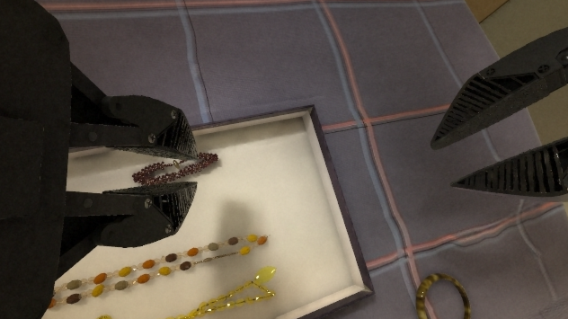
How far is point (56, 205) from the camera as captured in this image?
66 millimetres

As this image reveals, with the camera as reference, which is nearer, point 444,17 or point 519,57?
point 519,57

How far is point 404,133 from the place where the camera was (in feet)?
1.06

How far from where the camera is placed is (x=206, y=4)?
0.30 m

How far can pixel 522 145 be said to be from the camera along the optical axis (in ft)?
1.19

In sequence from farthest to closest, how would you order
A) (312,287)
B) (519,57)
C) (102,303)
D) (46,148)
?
(312,287) → (102,303) → (519,57) → (46,148)

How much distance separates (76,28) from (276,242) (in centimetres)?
29.5

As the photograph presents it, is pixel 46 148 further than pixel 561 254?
No

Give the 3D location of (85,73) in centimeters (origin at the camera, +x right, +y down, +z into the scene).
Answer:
(-19.4, -8.4, 25.1)

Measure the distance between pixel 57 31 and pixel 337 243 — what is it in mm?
260

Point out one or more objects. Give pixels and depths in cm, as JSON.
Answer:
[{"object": "mixed colour bead necklace", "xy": [80, 283], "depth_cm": 20.1}, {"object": "dark red bead necklace", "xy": [138, 180], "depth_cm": 23.3}, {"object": "brown mottled bangle", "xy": [423, 284], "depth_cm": 27.1}, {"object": "yellow bead necklace", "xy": [263, 275], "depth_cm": 23.4}]

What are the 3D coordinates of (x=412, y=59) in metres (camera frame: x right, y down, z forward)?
(0.181, -0.140, 0.361)

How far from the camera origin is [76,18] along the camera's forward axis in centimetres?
26.3

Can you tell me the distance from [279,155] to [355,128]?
101 millimetres

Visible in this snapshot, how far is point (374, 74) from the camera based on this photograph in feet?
1.11

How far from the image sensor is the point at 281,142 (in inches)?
11.04

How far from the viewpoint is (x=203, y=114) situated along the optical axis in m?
0.27

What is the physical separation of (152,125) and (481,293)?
14.37 inches
